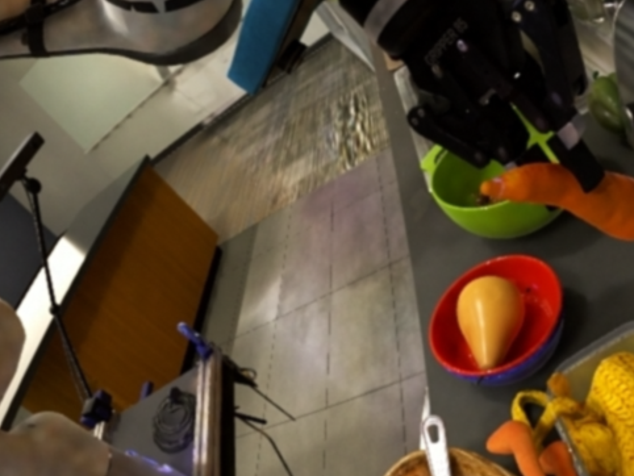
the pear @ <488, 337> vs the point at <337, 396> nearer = the pear @ <488, 337>
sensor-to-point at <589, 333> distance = 443mm
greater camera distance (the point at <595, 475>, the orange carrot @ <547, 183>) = the point at <595, 475>
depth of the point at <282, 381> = 2023mm
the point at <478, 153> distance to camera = 294mm
